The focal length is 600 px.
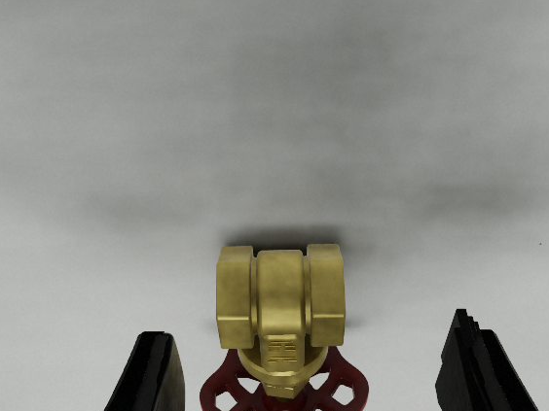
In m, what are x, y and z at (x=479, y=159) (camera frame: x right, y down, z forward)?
(0.044, -0.010, 0.130)

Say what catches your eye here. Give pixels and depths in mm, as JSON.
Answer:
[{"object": "brass gate valve", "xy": [274, 347], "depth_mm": 150}]

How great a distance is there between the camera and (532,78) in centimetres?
10.9

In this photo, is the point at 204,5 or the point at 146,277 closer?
the point at 204,5

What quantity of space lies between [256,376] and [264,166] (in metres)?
0.064

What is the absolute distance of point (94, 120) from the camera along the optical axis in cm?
11.8

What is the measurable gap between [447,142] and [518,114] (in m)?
0.015

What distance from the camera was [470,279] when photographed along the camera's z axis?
0.593 feet

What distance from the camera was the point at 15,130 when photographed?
0.120 metres

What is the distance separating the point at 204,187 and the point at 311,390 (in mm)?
90

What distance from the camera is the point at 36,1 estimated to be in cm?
9.4

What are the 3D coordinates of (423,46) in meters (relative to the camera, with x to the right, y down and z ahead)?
(0.026, -0.027, 0.102)

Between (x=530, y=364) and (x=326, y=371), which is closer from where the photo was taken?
(x=326, y=371)

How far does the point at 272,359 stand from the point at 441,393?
47 millimetres

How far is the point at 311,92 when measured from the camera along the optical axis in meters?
0.112

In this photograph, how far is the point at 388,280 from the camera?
0.181 metres

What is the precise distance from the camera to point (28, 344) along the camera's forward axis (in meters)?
0.222

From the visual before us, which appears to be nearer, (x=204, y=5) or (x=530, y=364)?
(x=204, y=5)
